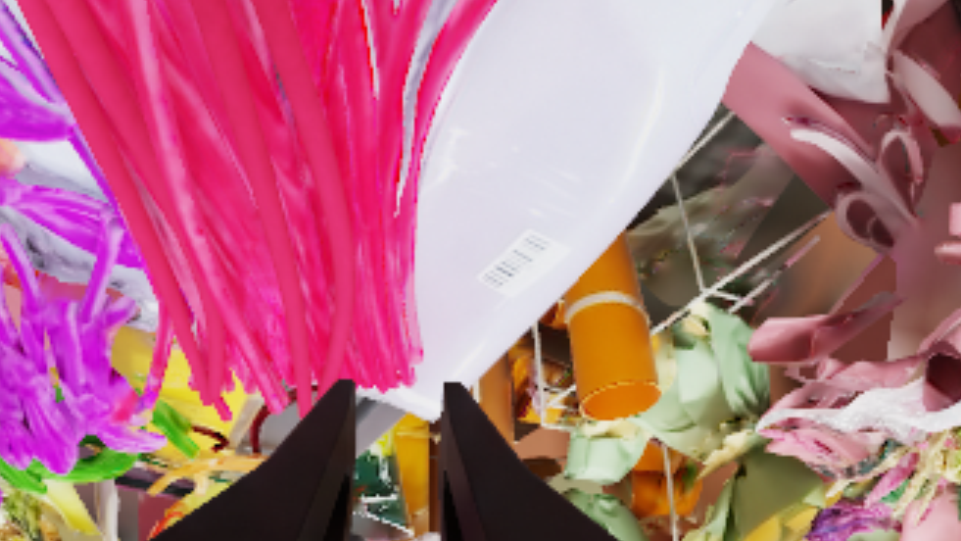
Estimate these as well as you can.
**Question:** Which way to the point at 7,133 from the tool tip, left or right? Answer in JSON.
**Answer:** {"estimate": "left"}

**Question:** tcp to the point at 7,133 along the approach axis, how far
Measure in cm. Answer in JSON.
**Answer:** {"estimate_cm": 10.6}

